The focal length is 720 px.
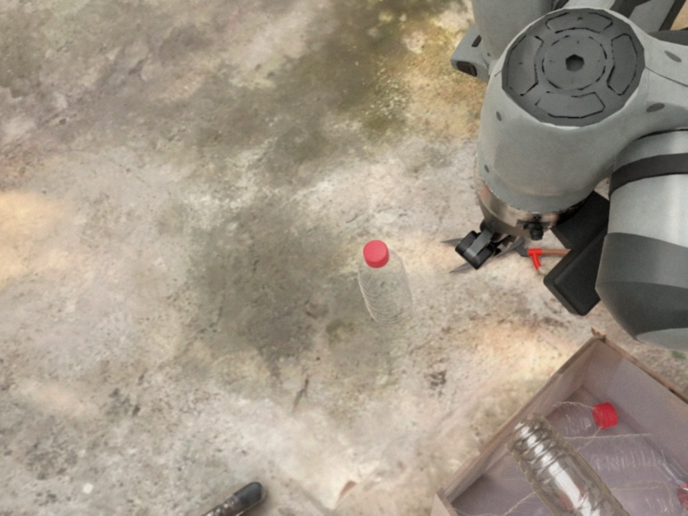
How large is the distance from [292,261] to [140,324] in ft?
0.807

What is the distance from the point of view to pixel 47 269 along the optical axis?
1.145m

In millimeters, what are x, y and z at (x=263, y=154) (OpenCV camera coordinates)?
(-133, -170, 1180)

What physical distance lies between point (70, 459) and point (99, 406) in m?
0.081

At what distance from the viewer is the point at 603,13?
377 mm

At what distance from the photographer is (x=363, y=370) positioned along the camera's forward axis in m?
0.989

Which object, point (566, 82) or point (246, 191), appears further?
point (246, 191)

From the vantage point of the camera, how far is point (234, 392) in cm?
101.0

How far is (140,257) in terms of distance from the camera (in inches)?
44.44

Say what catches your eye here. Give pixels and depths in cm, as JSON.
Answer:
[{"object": "clear plastic bottle", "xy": [546, 455], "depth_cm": 76.9}]

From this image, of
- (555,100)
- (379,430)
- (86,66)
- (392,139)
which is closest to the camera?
(555,100)

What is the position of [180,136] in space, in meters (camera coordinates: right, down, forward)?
(-0.278, -0.207, 1.223)

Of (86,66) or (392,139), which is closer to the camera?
(392,139)

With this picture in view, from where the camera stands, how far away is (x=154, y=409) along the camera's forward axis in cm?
101.6

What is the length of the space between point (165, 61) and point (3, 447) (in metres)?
0.704

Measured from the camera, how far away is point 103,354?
106.5 centimetres

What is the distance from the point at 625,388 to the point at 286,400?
1.431 ft

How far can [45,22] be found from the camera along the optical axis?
135.5 cm
